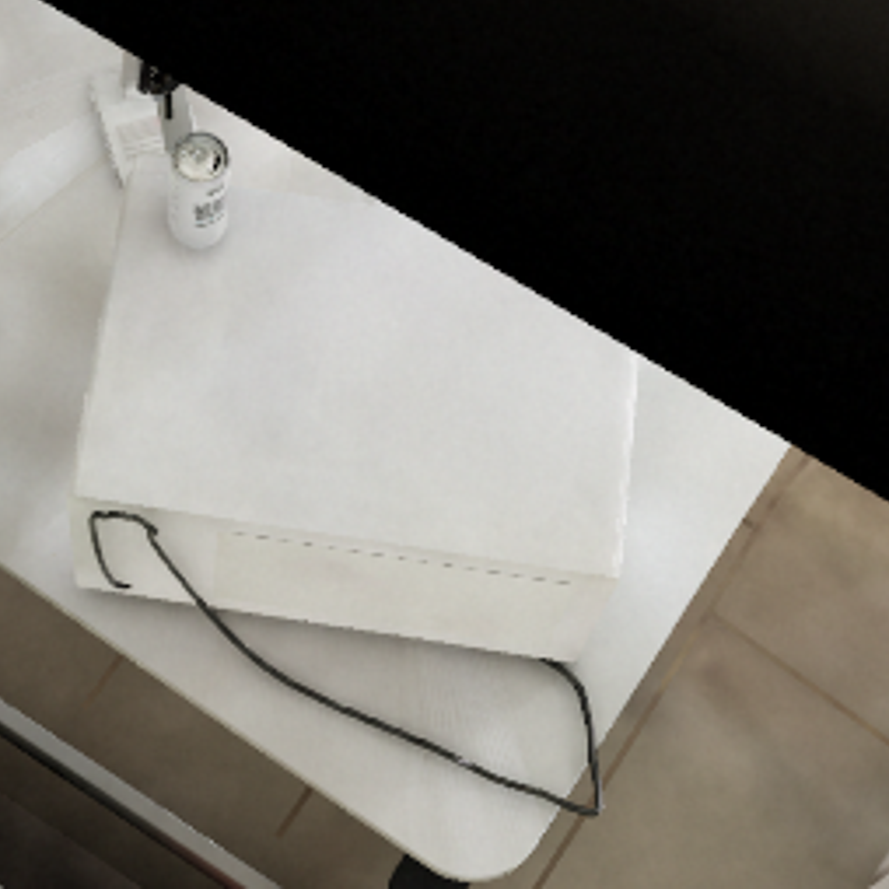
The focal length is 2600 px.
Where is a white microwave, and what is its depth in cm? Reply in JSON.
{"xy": [260, 439], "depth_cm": 251.7}
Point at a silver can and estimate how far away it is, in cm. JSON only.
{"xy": [204, 211], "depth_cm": 251.7}
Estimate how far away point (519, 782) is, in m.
2.69
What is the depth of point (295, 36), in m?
1.00
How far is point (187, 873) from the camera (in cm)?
338.6
